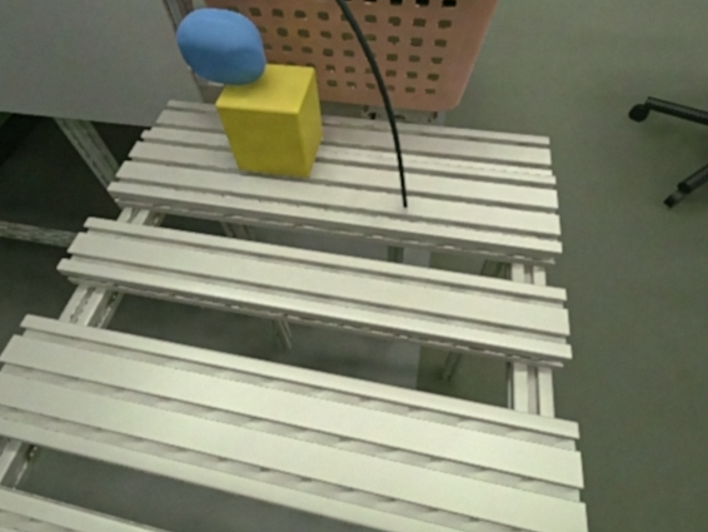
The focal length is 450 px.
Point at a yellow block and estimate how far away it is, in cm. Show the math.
Position in the image: (282, 97)
Edge pixels: (221, 10), (305, 177)
Size in the image = √((305 - 221)² + (177 - 10)²) = 187 px
True size ≈ 16.6 cm
Depth = focal length × true size / size in the image = 450 × 16.6 / 187 = 39.9 cm
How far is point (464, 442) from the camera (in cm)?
31.4
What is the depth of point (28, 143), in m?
1.654
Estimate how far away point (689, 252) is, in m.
1.231
